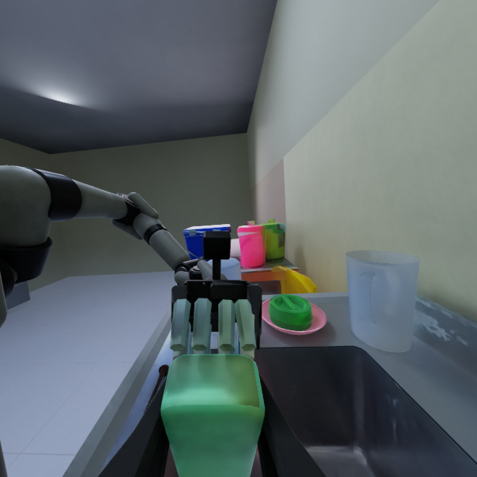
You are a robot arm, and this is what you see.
[request] What depth would a depth sensor at the camera report for the tall translucent pitcher seen at <380, 321> in mm? Don't use digits.
[reply] four hundred twenty-four millimetres
[request] Tell me how long the tall translucent pitcher seen at <380, 321> is, end to end. Give it in mm. Don't use digits.
[reply] two hundred fifty-three millimetres
[request] So which is further, the green scrub brush seen at <203, 401> or the green lid seen at <283, 306>?
[reply] the green lid
